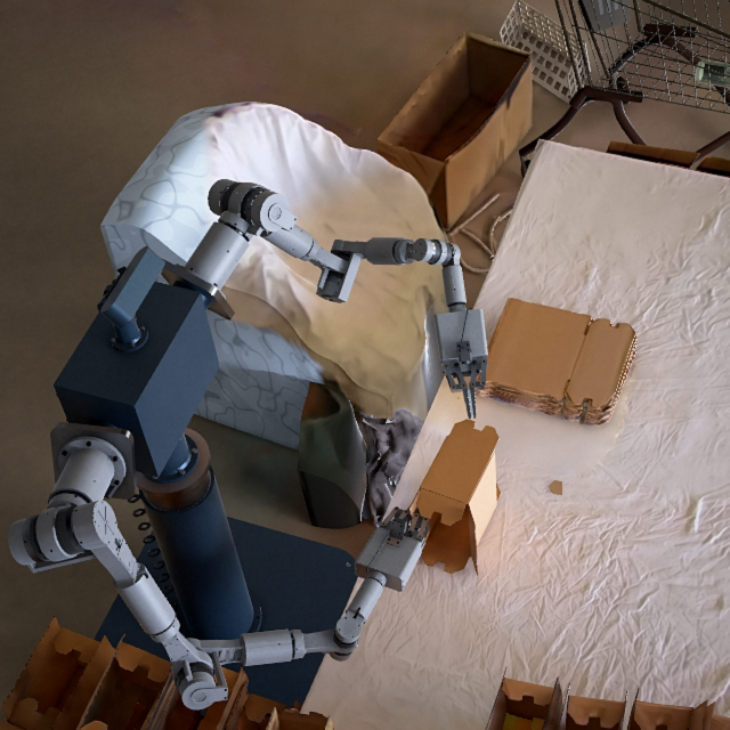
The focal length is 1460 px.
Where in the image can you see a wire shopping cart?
(607, 9)

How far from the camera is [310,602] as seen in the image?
3394mm

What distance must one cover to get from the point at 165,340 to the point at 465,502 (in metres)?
0.649

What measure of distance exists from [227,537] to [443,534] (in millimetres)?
467

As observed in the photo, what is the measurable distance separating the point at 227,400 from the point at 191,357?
4.180 feet

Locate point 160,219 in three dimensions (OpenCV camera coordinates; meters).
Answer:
(-0.495, -0.352, 3.534)

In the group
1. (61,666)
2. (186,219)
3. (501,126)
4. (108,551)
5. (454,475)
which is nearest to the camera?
(108,551)

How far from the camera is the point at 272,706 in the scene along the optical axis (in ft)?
9.280

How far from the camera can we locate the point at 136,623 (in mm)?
3399

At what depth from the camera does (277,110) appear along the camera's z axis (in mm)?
3747

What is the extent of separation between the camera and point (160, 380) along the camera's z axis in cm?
257.5

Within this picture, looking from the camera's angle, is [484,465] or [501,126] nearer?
[484,465]

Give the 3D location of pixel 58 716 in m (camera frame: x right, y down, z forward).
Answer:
(-0.597, 0.686, 2.848)

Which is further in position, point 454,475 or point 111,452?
point 454,475

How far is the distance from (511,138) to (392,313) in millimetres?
1175

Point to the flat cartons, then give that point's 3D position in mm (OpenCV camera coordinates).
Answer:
(598, 357), at (497, -16, 3114)

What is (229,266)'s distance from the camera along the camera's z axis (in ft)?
9.103

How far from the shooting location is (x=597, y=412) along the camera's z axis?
303.9 cm

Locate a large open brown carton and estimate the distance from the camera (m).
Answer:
(428, 131), 4.665 m

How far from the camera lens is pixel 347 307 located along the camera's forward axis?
3664 mm

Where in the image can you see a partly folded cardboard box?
(452, 511)
